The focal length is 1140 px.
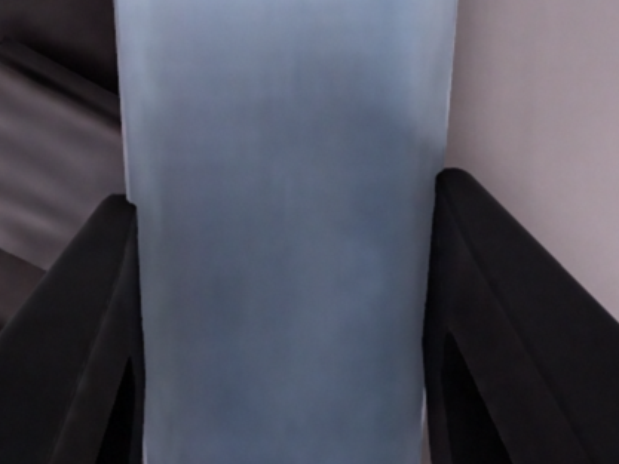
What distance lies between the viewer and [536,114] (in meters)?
0.109

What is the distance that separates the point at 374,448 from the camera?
4.50 inches

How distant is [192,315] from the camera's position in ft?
0.345

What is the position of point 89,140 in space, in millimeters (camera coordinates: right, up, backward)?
(-31, 13, -156)

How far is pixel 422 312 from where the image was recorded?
10.7 centimetres

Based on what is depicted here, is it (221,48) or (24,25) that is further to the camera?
(24,25)

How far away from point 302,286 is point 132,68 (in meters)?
0.026

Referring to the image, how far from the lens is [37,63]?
0.513ft

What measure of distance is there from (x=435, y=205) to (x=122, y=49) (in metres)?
0.030

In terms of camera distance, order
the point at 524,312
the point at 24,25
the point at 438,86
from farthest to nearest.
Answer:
the point at 24,25 → the point at 438,86 → the point at 524,312

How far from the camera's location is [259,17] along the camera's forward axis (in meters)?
0.091

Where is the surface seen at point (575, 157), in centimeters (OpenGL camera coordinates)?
(2.6, 0.7, -11.1)

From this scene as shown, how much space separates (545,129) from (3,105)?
0.078 metres

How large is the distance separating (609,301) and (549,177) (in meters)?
0.017

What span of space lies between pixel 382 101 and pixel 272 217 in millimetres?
14

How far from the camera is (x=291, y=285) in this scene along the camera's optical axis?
0.104 meters

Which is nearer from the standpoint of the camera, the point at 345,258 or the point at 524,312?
the point at 524,312

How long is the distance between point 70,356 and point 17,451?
1.1cm

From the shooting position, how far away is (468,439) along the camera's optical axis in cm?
9.5

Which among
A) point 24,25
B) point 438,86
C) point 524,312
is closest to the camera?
point 524,312

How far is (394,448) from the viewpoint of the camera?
0.376ft

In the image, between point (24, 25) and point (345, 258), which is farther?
point (24, 25)

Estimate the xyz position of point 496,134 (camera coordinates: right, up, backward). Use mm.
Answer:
(18, 9, -109)
